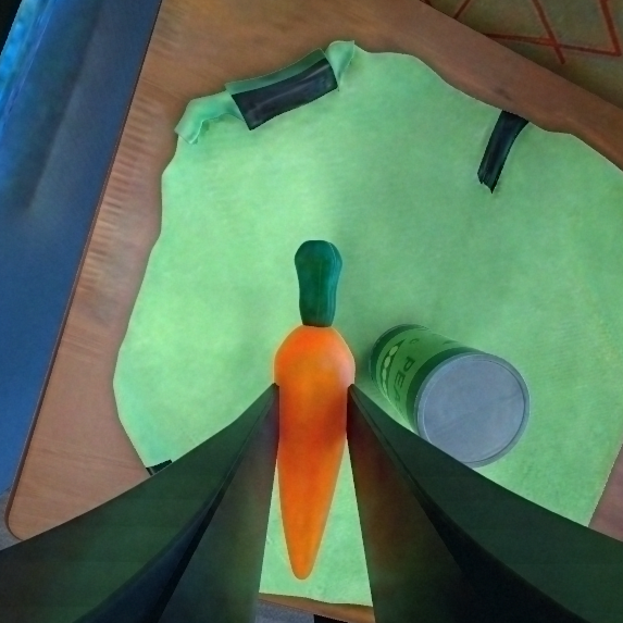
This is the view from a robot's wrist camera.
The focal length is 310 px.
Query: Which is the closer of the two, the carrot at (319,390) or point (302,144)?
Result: carrot at (319,390)
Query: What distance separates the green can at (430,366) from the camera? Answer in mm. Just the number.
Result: 117
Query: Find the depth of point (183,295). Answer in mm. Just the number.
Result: 157
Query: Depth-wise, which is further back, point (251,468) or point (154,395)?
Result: point (154,395)
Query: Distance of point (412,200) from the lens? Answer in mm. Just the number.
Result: 162
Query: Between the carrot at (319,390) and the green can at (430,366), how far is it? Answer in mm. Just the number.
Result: 46
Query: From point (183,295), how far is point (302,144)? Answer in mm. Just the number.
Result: 97
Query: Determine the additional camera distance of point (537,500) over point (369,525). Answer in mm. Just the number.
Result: 121
